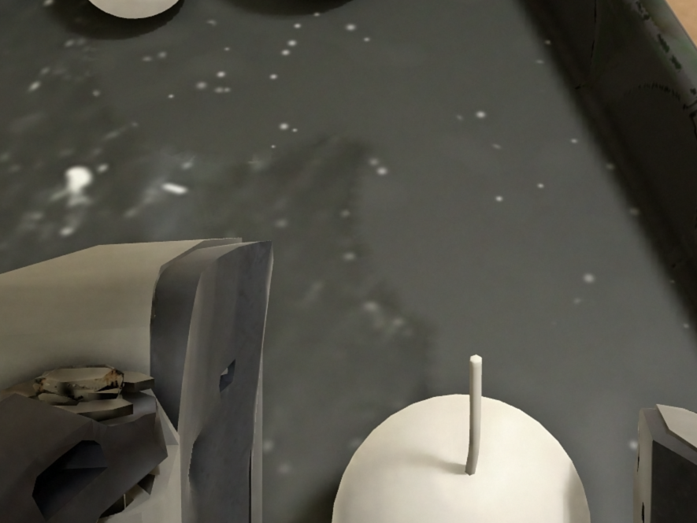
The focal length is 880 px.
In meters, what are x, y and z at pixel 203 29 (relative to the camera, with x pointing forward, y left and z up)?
(0.184, 0.030, 0.048)

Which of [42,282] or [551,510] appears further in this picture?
[551,510]

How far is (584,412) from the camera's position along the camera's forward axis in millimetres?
134

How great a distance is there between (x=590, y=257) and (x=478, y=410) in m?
0.07

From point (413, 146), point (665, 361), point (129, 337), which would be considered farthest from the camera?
point (413, 146)

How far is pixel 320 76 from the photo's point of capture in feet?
0.57

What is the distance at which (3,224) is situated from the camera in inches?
6.30

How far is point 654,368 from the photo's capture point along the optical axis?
0.451ft

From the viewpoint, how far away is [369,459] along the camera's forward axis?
0.10m

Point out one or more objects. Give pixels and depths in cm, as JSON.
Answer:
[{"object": "round white candle", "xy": [474, 484], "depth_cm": 9.0}]

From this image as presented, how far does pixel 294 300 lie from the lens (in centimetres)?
14.8

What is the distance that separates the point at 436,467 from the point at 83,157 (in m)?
0.10

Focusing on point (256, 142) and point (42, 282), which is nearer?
point (42, 282)

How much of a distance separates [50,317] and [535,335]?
95mm

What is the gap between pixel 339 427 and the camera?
13.6 centimetres

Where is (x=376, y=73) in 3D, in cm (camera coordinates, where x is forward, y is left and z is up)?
(17.5, -0.6, 3.8)

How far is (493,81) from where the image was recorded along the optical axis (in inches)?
6.78

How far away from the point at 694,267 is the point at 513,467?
70 millimetres
